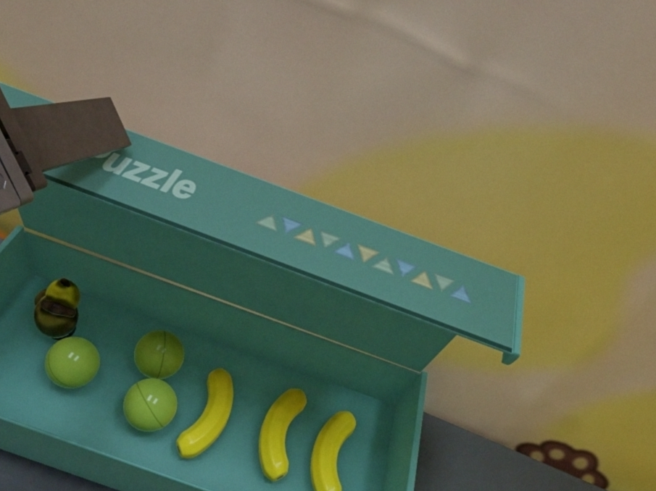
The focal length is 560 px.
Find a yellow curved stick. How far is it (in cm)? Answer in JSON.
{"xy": [281, 413], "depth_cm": 38.2}
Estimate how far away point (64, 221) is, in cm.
37.1
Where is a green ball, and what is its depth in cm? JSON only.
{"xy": [160, 405], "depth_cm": 35.2}
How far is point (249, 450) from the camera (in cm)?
37.9
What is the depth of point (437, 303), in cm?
25.4
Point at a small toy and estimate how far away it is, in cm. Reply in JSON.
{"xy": [61, 294], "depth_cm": 37.5}
